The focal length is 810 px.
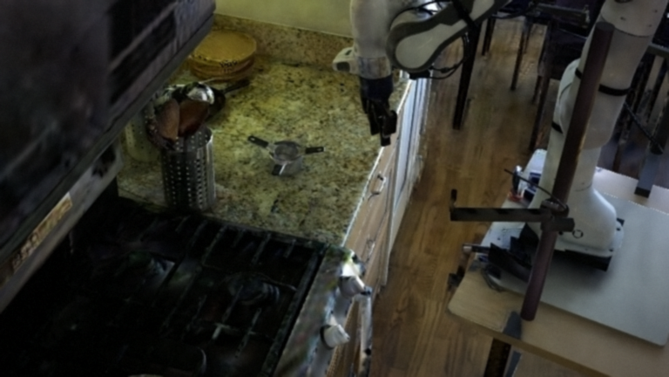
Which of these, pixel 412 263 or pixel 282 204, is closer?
pixel 282 204

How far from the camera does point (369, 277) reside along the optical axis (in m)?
2.555

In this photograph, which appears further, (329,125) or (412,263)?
(412,263)

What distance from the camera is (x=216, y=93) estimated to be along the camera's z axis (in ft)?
7.265

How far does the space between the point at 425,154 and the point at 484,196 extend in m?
0.365

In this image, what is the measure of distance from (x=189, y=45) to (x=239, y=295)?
1.755ft

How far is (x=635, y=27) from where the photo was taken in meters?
1.513

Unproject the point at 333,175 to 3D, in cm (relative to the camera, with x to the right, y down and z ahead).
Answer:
(-0.3, -3.1, 199.1)

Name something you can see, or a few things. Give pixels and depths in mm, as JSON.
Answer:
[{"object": "black stove", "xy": [270, 359], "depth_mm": 1514}, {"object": "silver measuring cup", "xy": [280, 167], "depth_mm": 1925}, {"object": "stove knob", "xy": [340, 337], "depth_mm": 1579}]

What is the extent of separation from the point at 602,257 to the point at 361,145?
2.154 ft

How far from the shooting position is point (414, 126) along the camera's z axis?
2.988 meters

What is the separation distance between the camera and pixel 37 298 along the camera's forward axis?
160.2 cm

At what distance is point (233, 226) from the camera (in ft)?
5.909

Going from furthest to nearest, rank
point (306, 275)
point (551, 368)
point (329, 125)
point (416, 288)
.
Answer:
1. point (416, 288)
2. point (551, 368)
3. point (329, 125)
4. point (306, 275)

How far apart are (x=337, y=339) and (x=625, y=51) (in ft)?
2.560

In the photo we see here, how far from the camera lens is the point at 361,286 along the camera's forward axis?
5.515 ft

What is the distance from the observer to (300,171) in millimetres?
1999

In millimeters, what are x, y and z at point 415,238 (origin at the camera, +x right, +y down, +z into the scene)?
(316, 197, 3180)
